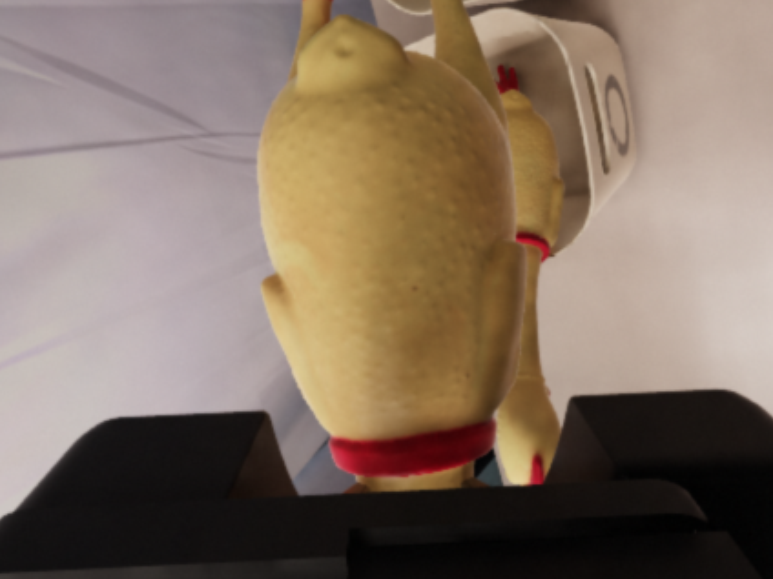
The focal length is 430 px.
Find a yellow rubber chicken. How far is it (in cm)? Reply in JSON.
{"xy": [383, 142], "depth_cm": 10.5}
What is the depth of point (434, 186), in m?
0.11
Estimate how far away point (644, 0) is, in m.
0.34
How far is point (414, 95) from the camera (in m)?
0.11
